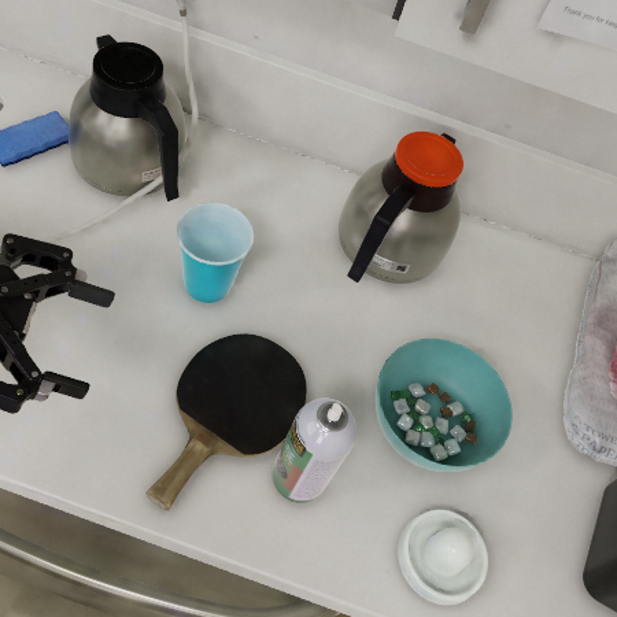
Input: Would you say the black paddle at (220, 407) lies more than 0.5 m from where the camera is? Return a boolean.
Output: True
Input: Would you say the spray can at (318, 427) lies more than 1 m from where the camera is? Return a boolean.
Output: False
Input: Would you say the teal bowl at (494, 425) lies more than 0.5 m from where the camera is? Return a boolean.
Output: True
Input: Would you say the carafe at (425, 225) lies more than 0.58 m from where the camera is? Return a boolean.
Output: True
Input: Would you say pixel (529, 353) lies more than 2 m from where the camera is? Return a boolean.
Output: False
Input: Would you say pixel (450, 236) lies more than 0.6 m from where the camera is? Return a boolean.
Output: True
